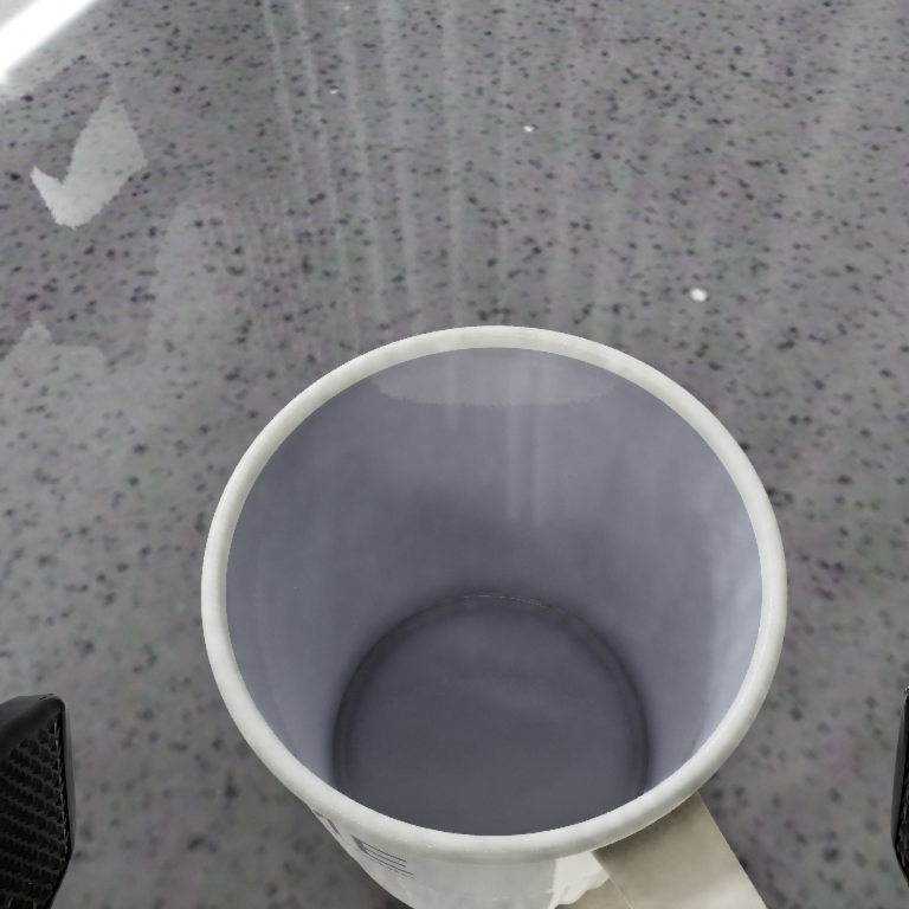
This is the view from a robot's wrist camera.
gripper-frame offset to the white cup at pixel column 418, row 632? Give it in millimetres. Shift 12 millimetres to the left, 30 millimetres down and 105 millimetres forward.
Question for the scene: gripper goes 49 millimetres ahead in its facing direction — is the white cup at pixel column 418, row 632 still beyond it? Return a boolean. true
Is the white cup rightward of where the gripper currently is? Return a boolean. false
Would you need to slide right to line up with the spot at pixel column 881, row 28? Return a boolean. true
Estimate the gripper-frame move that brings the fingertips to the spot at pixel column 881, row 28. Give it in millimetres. The TCP reaches the spot at pixel column 881, row 28 after a tool-frame translation of 147 millimetres to the right, 126 millimetres up and 273 millimetres forward.
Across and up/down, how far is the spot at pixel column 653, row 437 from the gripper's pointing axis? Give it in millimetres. To line the gripper up with the spot at pixel column 653, row 437 in its own frame, it should move 29 millimetres to the right and 29 millimetres up.
